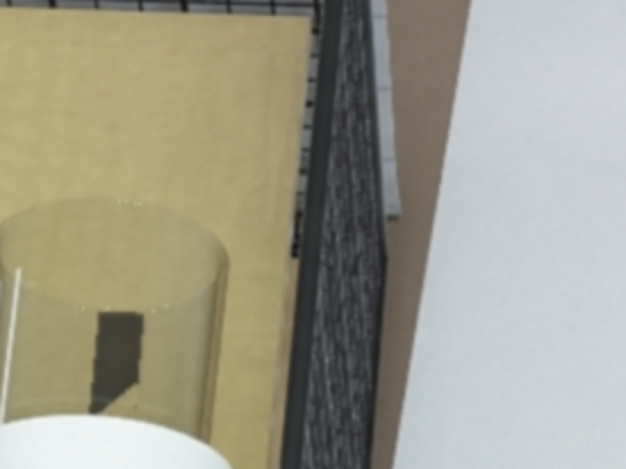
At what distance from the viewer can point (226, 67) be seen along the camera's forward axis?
98.8 centimetres

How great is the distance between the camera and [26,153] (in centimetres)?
97.6

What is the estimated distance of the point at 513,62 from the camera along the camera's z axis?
3.830ft

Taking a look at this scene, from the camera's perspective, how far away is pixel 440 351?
1.110 m

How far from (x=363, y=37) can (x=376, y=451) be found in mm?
151

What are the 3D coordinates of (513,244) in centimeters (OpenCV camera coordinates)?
(6.7, 0.3, 113.0)

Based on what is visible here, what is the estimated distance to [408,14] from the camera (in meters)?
1.178

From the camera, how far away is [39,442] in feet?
2.786

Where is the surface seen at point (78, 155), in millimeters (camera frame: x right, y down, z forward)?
(-68, -23, 975)

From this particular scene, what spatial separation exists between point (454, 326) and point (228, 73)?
16.5 centimetres

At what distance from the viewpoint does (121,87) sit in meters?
0.986

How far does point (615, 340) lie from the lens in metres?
1.109

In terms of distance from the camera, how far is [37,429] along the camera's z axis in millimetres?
851

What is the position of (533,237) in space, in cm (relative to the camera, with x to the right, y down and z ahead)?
(7.4, 0.1, 113.1)
